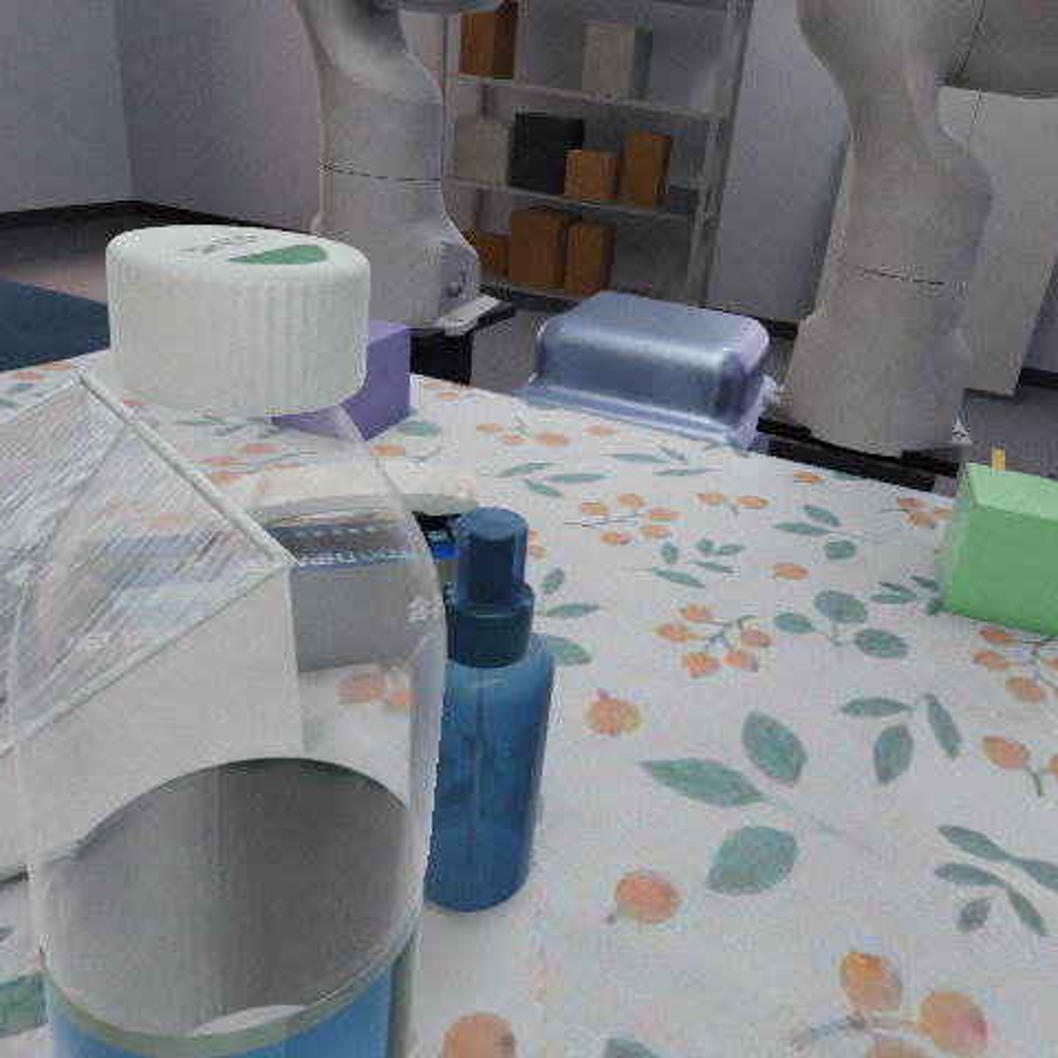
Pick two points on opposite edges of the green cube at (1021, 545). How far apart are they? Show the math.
Real size ≈ 9.5 cm
Edge pixels: (1003, 625), (1037, 476)
Apparent size = √((1037 − 1003)² + (625 − 476)²) = 153 px
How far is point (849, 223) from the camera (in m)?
0.735
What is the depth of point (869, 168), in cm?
70.2
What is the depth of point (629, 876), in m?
0.324
